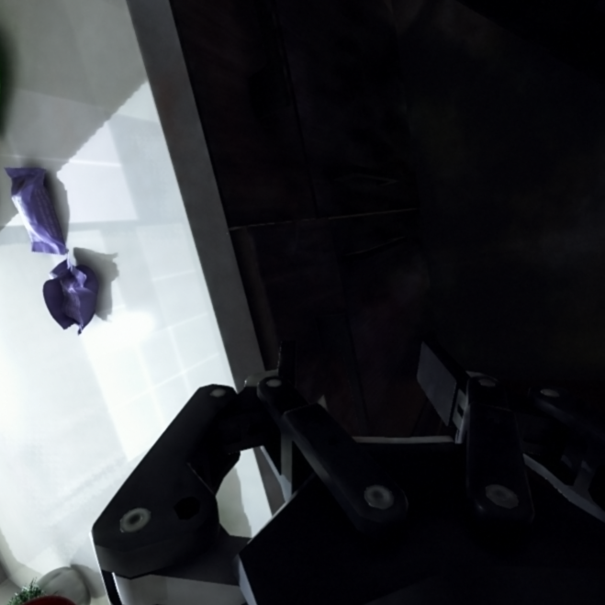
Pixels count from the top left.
point column 117, row 459 camera depth (centimetres) = 39.3
the purple sachet located at column 72, row 303 vs point column 482, row 581 depth delta (centimetres) = 28.3
point column 32, row 329 distance from lens (centimetres) = 41.0
point column 68, row 376 vs point column 140, row 551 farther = point column 68, row 376
point column 444, row 379 z-depth (centimetres) = 13.7
point column 593, row 507 depth from viewpoint (centimetres) = 9.5
the purple sachet located at column 72, row 303 ↔ point column 444, row 379 distance (centimetres) = 32.4
est. distance point column 117, row 459 to point column 32, row 329 (centimetres) = 18.3
